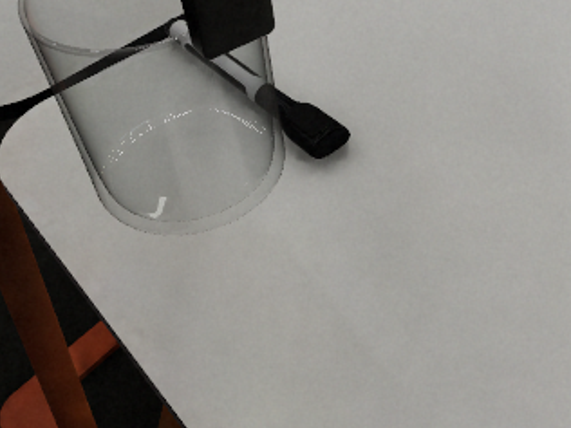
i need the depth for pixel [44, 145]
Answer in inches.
Estimated at 16.2 in.
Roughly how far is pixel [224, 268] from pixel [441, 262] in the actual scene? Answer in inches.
About 3.1 in.
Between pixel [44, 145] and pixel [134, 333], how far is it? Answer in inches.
It comes to 4.7 in.
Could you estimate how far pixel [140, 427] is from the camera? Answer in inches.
The depth is 41.4 in.
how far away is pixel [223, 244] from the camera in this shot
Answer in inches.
Roughly 14.0 in.
